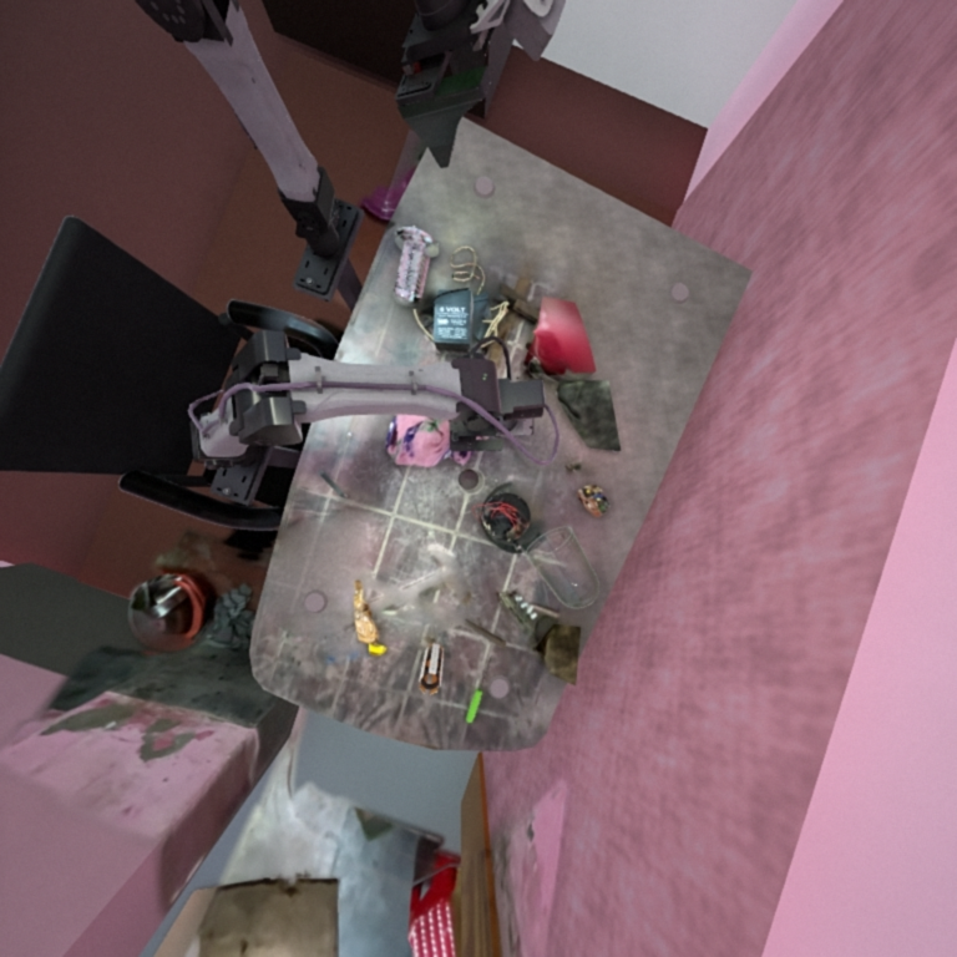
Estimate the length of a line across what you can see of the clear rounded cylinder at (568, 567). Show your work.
True size ≈ 9.5 cm
Edges: (547, 583), (585, 555)
Apparent size = sqrt((585 - 547)^2 + (583 - 555)^2) = 47 px
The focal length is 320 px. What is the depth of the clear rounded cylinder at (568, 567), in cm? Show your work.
Depth = focal length * true size / apparent size = 320 * 9.5 / 47 = 64.7 cm
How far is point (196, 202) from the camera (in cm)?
143.2
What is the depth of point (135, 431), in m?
0.765
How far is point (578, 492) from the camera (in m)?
0.705
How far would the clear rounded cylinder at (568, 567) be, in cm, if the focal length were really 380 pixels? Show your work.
Depth = focal length * true size / apparent size = 380 * 9.5 / 47 = 76.8 cm
